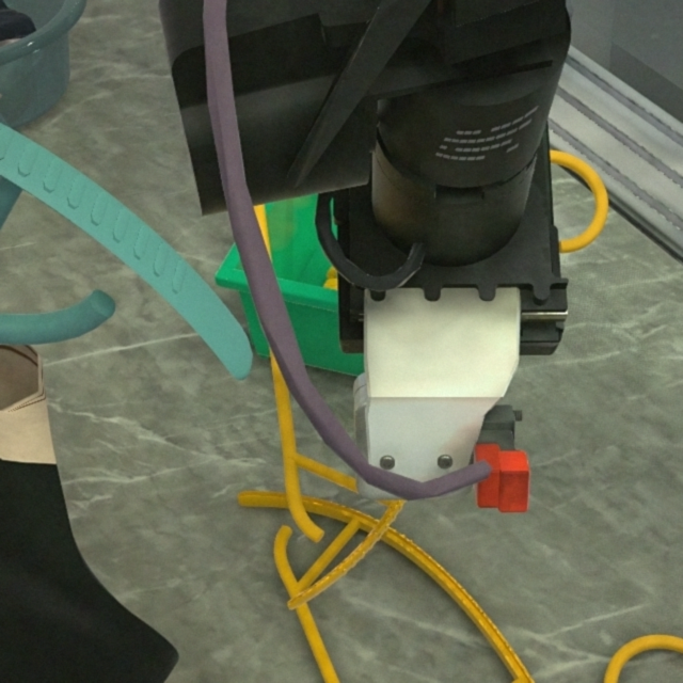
In this image, the depth of the teal hanger at <22, 160> is roughly twenty-seven centimetres.
From the lens, the yellow hanger at <289, 467> is about sixty-four centimetres away.
The yellow hanger at <289, 467> lies at a distance from the teal hanger at <22, 160> of about thirty-nine centimetres.
The range from the camera to point <245, 215> is thirty-six centimetres.
Between point <404, 619> and point <104, 647>, the one that comes first in depth is point <104, 647>.
The range from the camera to point <329, 203> is forty-six centimetres.
